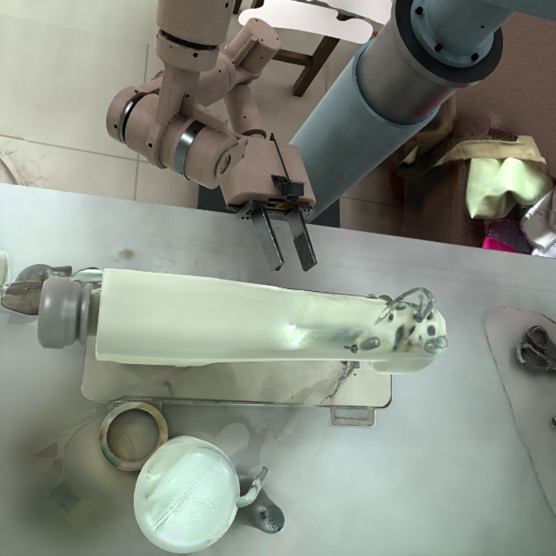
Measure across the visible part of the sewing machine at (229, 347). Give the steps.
Real size: about 47.7 cm
Opposite edges: (37, 330), (429, 365)
Size in the image = sqrt((429 - 37)^2 + (365 - 330)^2) = 394 px
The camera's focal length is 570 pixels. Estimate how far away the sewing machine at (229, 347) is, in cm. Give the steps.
Depth = focal length * real size / size in the image = 570 * 47.7 / 394 = 69.0 cm
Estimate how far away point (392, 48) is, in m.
0.856
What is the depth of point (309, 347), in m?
0.675
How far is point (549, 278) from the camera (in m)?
1.074
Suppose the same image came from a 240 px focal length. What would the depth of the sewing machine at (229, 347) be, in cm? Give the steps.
Depth = focal length * real size / size in the image = 240 * 47.7 / 394 = 29.1 cm
